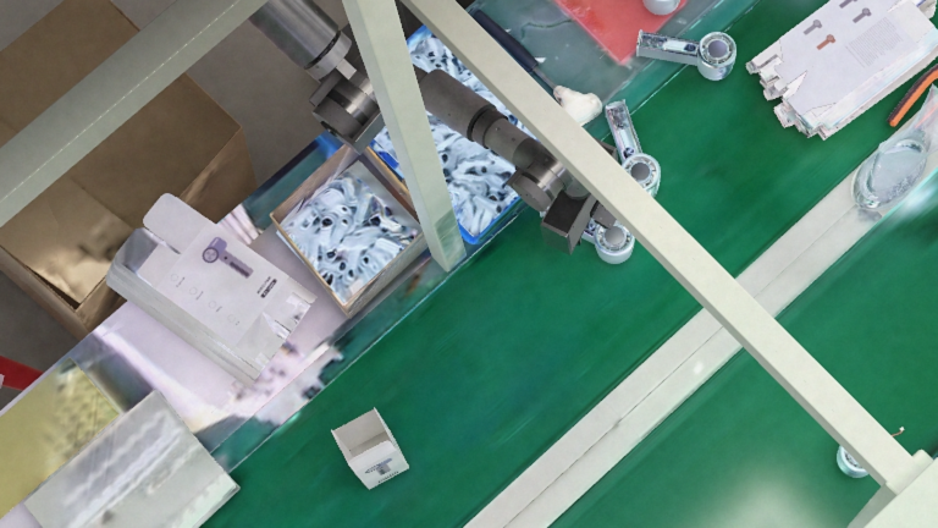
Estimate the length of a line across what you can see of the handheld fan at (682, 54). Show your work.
Actual span ≈ 15.6 cm
Edge pixels: (636, 53), (735, 56)
Span in pixels = √((735 - 636)² + (56 - 53)²) = 99 px
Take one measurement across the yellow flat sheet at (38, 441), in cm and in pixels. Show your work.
Actual span ≈ 12.3 cm
Edge pixels: (9, 408), (60, 466)
Span in pixels = √((60 - 9)² + (466 - 408)²) = 77 px
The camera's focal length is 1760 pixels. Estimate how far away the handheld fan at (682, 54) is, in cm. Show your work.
Distance = focal length × actual span / span in pixels = 1760 × 15.6 / 99 = 277.3 cm
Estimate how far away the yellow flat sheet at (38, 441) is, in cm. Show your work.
Distance = focal length × actual span / span in pixels = 1760 × 12.3 / 77 = 281.1 cm
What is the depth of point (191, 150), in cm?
300.4
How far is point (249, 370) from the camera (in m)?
2.624
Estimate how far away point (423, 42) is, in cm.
275.5
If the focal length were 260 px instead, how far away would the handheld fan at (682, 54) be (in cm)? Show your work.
Distance = focal length × actual span / span in pixels = 260 × 15.6 / 99 = 41.0 cm
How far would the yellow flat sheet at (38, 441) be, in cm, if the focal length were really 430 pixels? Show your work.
Distance = focal length × actual span / span in pixels = 430 × 12.3 / 77 = 68.7 cm
